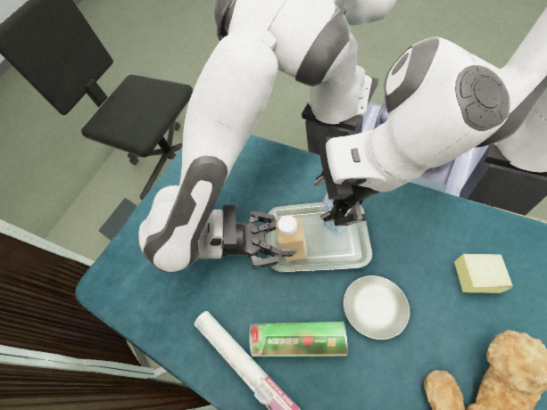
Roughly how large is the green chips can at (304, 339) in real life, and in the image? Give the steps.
Actual size ≈ 19.5 cm
Opposite edges: (249, 339), (347, 339)
Size in the image = 347 - 249 = 98 px
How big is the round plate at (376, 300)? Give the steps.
Actual size ≈ 13.4 cm
Opposite edges: (343, 307), (409, 307)
Size in the image = 409 - 343 = 66 px
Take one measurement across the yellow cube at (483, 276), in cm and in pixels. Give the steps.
Actual size ≈ 7.6 cm
Opposite edges: (483, 254), (483, 292)
Size in the image = 292 - 254 = 38 px
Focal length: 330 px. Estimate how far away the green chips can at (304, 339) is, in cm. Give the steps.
Depth = focal length · actual size / size in the image = 330 · 19.5 / 98 = 65.7 cm
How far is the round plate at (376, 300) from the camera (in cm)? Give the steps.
Depth = focal length · actual size / size in the image = 330 · 13.4 / 66 = 67.0 cm
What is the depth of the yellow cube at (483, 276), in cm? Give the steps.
Depth = focal length · actual size / size in the image = 330 · 7.6 / 38 = 66.0 cm
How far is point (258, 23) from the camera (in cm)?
45.8
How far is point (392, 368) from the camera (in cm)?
65.1
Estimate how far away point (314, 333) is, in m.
0.656
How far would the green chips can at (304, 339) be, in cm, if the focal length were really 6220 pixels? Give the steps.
Depth = focal length · actual size / size in the image = 6220 · 19.5 / 98 = 1237.7 cm
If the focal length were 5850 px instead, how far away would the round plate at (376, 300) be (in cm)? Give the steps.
Depth = focal length · actual size / size in the image = 5850 · 13.4 / 66 = 1187.7 cm
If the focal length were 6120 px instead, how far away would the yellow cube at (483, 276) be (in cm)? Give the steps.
Depth = focal length · actual size / size in the image = 6120 · 7.6 / 38 = 1224.0 cm
